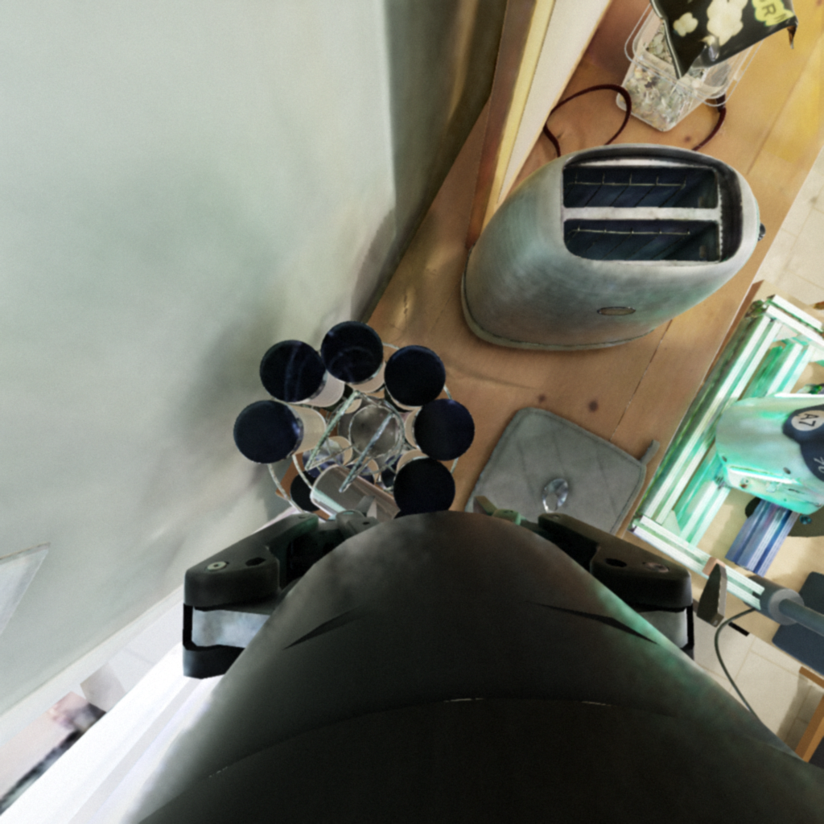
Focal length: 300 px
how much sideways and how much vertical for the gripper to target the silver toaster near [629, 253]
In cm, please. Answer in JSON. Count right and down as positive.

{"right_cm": 23.6, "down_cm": -24.6}

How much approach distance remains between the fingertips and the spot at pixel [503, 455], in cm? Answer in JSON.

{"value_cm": 25.3}

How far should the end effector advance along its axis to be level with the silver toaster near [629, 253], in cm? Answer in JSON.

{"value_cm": 13.9}

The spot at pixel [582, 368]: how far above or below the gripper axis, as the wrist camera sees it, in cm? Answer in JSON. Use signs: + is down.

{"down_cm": -13.8}

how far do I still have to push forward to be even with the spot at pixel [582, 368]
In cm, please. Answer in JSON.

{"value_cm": 26.0}

